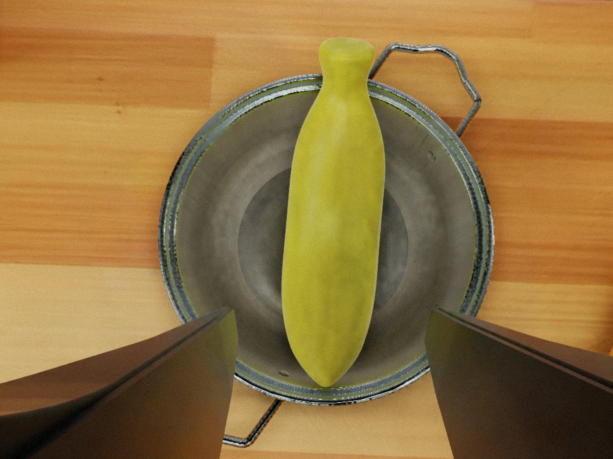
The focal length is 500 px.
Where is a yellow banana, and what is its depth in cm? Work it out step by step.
Location: (329, 269)
Edges: (320, 385), (348, 37)
Size in the image = √((348 − 320)² + (385 − 37)²) = 349 px
Actual size ≈ 9.4 cm
Depth = focal length × actual size ÷ size in the image = 500 × 9.4 ÷ 349 = 13.5 cm
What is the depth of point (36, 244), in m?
0.178
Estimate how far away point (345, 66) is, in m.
0.131
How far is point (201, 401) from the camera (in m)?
0.079
